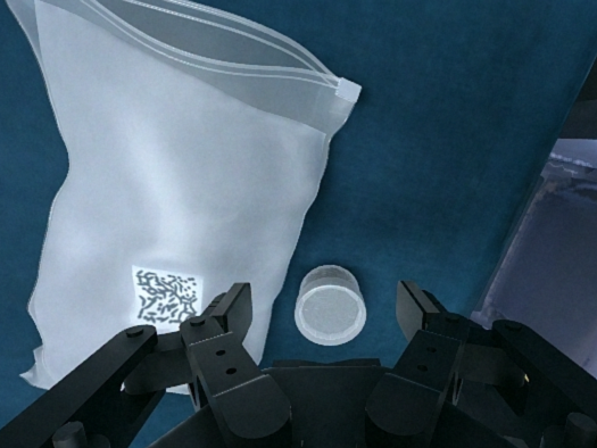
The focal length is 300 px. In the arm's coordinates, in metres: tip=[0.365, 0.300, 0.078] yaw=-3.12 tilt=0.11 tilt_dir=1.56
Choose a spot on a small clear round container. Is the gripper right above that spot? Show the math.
Small clear round container: at (314, 275)
Spot straight below the gripper: (323, 236)
Offset right in the picture ≈ -0.008 m
Offset up in the picture ≈ -0.027 m
Picture right, in the arm's axes = (cos(yaw), sin(yaw)) = (cos(-3.12), sin(-3.12)) = (-1.000, -0.022)
Picture up, in the arm's axes = (-sin(yaw), cos(yaw)) = (0.022, -1.000)
Move = offset right × picture right + offset up × picture up = -0.008 × (-1.000, -0.022) + (-0.027) × (0.022, -1.000) = (0.007, 0.027) m
Target = tip + move = (0.365, 0.300) + (0.007, 0.027) = (0.372, 0.327) m
Distance to move = √(0.007² + 0.027²) = 0.028 m
Lined up (within 0.02 m)? 0.028 ≥ 0.02, so no
